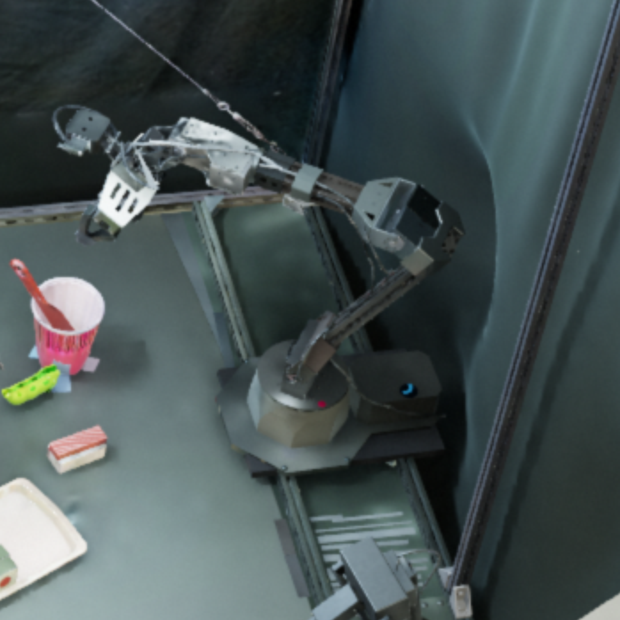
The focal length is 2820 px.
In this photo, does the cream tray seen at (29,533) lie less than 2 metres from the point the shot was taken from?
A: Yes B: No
B
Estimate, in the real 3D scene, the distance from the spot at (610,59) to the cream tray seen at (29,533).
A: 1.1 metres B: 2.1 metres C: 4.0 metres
A
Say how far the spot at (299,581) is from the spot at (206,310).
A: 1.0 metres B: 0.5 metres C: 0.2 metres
B
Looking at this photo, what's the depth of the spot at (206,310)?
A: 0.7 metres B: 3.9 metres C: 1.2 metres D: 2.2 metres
B
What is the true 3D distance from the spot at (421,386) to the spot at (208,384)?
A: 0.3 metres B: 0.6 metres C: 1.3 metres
A
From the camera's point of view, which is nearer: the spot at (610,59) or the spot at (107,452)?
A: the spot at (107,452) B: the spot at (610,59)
B
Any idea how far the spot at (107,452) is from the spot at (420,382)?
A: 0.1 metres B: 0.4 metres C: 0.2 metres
B
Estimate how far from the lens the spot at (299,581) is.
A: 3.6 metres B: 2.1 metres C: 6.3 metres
A
